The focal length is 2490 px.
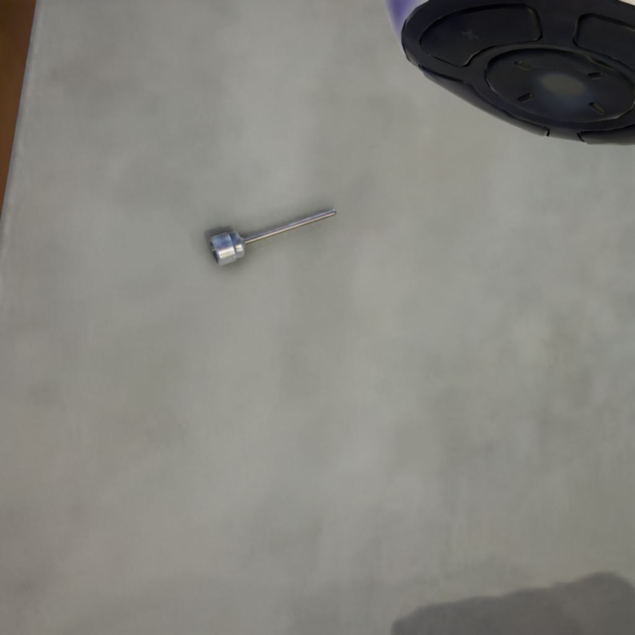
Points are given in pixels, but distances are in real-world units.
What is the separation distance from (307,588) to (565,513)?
0.074 meters

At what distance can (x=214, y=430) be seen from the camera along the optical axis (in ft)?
2.259

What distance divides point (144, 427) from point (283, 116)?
97mm

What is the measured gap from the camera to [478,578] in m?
0.684

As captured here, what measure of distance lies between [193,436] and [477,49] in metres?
0.216

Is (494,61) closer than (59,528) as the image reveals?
Yes

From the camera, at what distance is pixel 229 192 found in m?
0.702

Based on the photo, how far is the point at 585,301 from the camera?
0.700m

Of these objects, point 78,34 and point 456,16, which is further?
point 78,34

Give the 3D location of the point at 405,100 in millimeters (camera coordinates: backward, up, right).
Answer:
(-710, 62, 25)

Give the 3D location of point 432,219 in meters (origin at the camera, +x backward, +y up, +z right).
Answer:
(-0.703, 0.028, 0.032)

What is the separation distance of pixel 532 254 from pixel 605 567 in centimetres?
9.0

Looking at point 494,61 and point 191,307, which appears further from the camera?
point 191,307

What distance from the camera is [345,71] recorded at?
0.710m

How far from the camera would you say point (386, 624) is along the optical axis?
68.0 centimetres

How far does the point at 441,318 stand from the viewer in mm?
698

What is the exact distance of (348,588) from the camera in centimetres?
68.2

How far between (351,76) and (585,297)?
9.2 centimetres

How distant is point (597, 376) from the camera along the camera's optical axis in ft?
2.285

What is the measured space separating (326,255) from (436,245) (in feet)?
0.102

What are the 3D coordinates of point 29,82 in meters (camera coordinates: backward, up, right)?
(-0.706, 0.067, -0.082)
